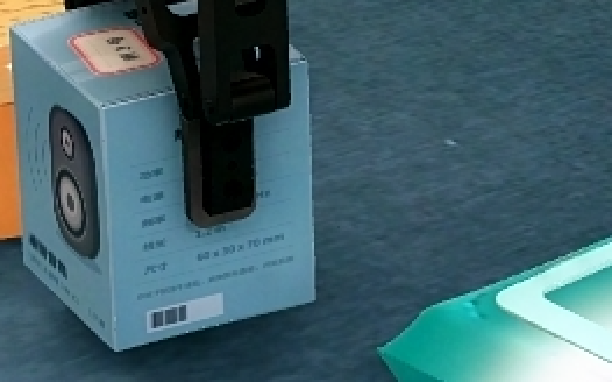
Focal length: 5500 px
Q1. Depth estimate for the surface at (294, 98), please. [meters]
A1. ~1.69 meters

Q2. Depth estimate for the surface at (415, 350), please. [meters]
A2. ~1.68 meters

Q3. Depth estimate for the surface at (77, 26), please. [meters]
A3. ~1.71 meters

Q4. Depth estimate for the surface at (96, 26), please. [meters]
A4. ~1.71 meters

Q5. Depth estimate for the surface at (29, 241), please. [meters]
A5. ~1.74 meters

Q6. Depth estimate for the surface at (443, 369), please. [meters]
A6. ~1.67 meters

